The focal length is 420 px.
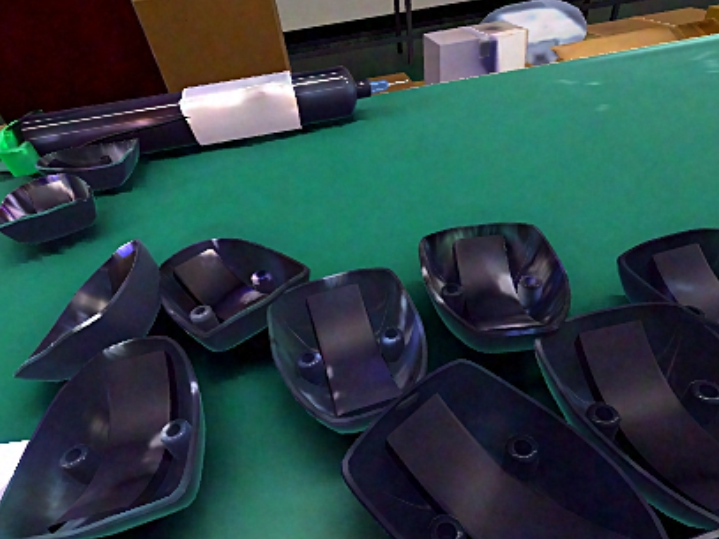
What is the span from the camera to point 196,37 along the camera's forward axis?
4.370 feet

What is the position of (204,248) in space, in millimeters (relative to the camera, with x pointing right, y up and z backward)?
(-48, 5, -135)

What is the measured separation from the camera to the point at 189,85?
139.7cm

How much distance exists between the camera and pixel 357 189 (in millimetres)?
183

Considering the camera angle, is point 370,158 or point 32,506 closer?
point 32,506

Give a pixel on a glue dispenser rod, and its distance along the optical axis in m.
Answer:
(322, 94), 0.240 m

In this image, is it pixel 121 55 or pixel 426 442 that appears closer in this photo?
pixel 426 442

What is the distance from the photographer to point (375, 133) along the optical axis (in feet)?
0.766

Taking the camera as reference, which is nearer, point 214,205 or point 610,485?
point 610,485

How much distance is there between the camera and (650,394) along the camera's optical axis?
78mm

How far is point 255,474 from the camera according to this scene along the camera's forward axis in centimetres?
8.4

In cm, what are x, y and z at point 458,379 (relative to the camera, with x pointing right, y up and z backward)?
(2.0, -2.2, -8.0)

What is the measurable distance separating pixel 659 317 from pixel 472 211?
8.0cm

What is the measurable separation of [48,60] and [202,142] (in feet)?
0.770

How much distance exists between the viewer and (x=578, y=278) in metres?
0.118

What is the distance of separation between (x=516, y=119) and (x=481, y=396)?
0.184m

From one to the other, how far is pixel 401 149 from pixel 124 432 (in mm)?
169

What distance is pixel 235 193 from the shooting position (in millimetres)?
197
